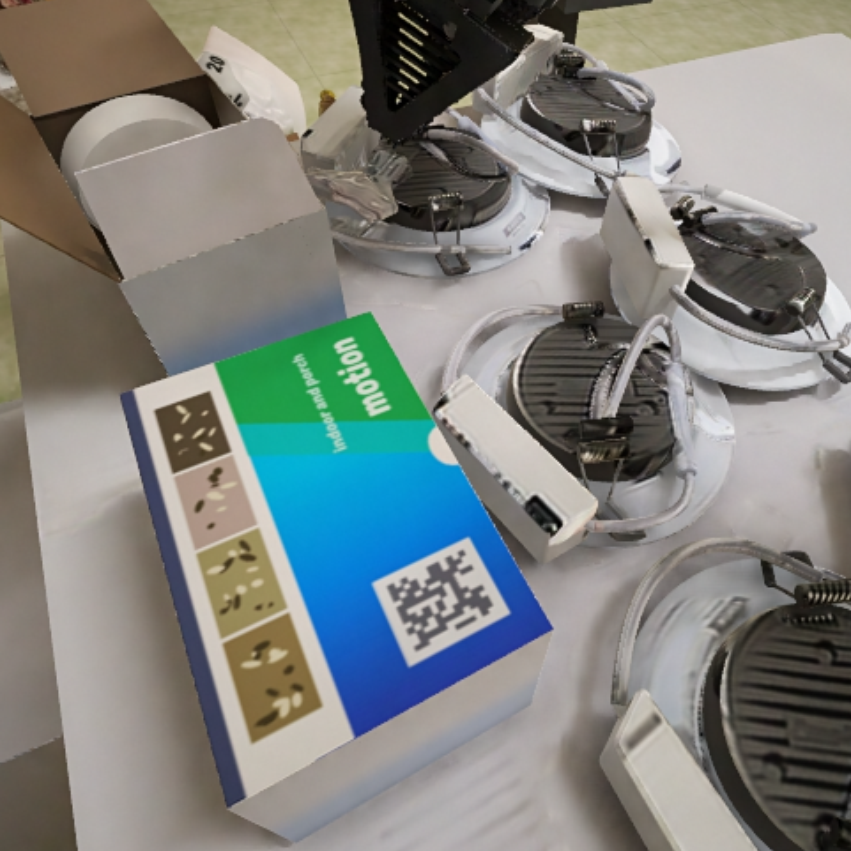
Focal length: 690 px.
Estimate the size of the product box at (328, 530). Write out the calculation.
Real span ≈ 13.2 cm
Endpoints: (267, 345), (409, 776)
Span in the image = √((409 - 267)² + (776 - 345)²) = 454 px
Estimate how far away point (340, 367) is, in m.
0.212
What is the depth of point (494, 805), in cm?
20.6
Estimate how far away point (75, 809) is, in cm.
19.9
